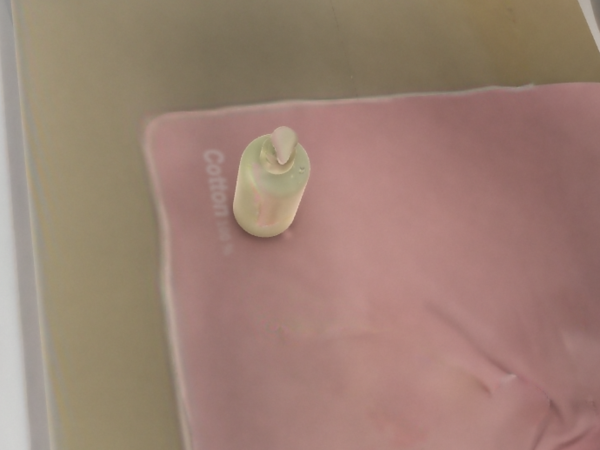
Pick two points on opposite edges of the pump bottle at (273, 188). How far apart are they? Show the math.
Actual size ≈ 7.0 cm
Edge pixels: (237, 176), (301, 197)
Size in pixels = √((301 - 237)² + (197 - 176)²) = 67 px
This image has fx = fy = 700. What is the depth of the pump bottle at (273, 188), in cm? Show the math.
Depth = focal length · actual size / size in pixels = 700 · 7.0 / 67 = 73.1 cm
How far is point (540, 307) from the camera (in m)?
0.866
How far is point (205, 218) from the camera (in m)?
0.802
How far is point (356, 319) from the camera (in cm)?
80.1
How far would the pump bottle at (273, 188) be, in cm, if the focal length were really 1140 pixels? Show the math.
Depth = focal length · actual size / size in pixels = 1140 · 7.0 / 67 = 119.1 cm
